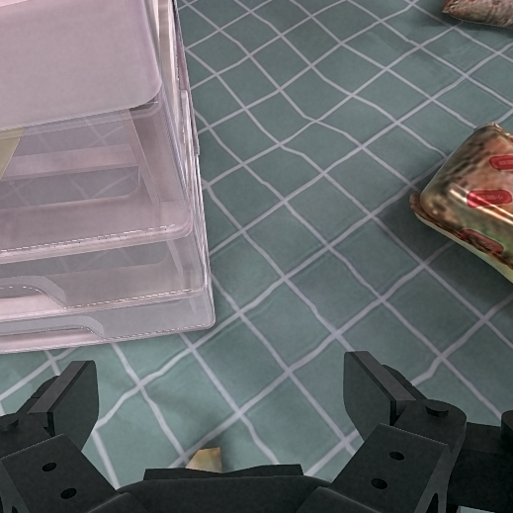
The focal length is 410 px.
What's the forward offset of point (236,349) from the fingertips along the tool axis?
Around 106 mm forward.
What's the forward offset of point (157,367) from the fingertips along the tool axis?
Around 103 mm forward.
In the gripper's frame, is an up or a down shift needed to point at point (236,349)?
In the end effector's frame, the vertical direction toward point (236,349) is down.
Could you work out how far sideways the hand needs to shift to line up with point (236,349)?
Probably 12 mm to the right.
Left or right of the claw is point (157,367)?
Left, I think.
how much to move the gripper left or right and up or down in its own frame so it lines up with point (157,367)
You'd move 37 mm to the left and 42 mm down.
